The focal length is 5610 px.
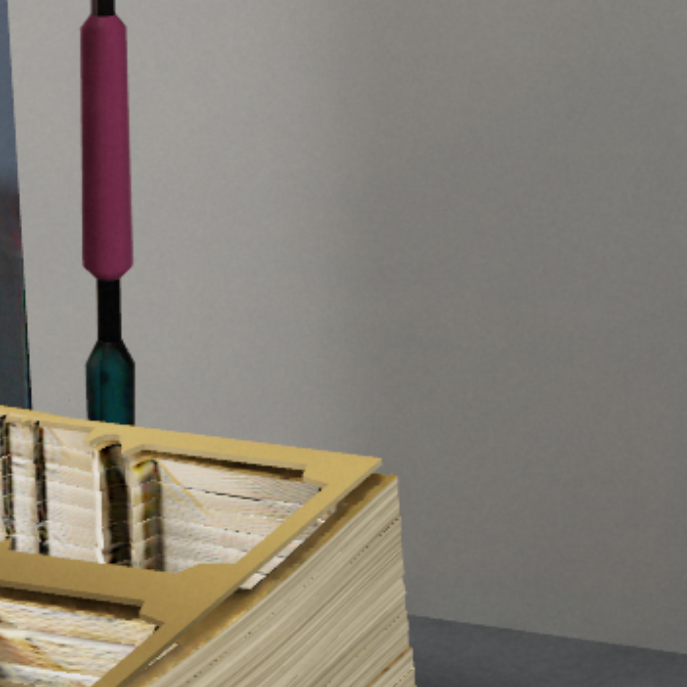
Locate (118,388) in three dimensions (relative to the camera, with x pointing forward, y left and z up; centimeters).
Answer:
(440.3, 17.7, -3.5)

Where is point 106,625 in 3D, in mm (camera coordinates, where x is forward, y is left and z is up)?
(3635, 154, -183)

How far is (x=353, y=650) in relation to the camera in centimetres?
379.4

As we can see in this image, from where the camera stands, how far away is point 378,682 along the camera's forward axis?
3830 millimetres

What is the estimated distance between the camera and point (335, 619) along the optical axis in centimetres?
376.0

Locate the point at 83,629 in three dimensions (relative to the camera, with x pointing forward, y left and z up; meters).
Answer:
(3.644, 0.169, -0.186)

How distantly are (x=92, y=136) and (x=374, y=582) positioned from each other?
26.01 inches

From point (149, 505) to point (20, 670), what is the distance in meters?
0.25

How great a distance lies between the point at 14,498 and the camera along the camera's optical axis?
155.88 inches

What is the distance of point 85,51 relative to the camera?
4335 mm

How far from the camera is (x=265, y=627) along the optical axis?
3658 mm

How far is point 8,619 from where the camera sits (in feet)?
12.03

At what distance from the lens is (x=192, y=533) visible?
3885 mm

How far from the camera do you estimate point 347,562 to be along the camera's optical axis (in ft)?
12.36
